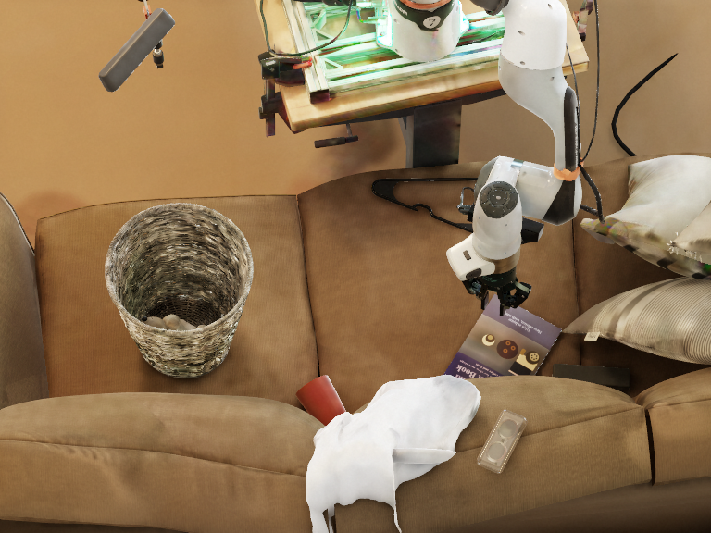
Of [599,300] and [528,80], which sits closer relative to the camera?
[528,80]

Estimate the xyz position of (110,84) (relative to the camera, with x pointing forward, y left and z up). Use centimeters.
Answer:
(358.4, 41.3, 30.7)

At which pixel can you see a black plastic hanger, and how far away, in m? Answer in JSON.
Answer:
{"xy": [386, 192], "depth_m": 4.345}

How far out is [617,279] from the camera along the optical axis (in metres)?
4.24

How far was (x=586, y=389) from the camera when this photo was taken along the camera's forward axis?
3717 millimetres

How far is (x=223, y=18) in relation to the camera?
17.126 feet

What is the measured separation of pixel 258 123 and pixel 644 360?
1.30 meters

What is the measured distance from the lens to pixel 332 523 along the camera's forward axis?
3.62 metres

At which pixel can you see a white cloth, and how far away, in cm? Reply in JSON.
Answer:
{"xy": [351, 458], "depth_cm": 348.7}

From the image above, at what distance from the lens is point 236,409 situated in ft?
12.09

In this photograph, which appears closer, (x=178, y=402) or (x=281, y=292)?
(x=178, y=402)

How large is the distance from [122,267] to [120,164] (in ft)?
3.28

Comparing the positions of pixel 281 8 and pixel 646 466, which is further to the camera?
pixel 281 8

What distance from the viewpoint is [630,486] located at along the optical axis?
3.66 metres

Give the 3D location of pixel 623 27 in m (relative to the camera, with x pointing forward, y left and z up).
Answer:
(5.191, -0.656, 0.585)

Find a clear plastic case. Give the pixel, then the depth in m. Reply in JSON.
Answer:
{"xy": [505, 427], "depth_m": 3.602}

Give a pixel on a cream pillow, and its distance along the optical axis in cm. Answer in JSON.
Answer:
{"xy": [700, 226], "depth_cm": 383.8}

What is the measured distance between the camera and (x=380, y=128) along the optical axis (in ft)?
16.50

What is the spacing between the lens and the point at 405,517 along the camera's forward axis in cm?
357.5

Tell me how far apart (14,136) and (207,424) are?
1609 mm

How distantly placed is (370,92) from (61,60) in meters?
1.24

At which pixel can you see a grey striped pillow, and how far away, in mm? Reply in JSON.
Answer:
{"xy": [681, 320], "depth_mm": 3883}

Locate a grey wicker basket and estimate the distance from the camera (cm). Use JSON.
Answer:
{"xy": [176, 357], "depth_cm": 399.5}
